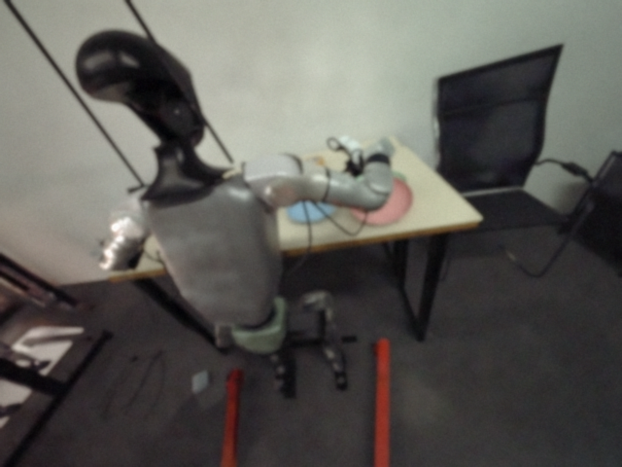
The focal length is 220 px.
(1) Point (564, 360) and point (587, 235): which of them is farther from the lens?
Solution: Point (587, 235)
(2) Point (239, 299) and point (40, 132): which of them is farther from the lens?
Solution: Point (40, 132)
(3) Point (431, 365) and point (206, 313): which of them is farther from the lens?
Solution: Point (431, 365)
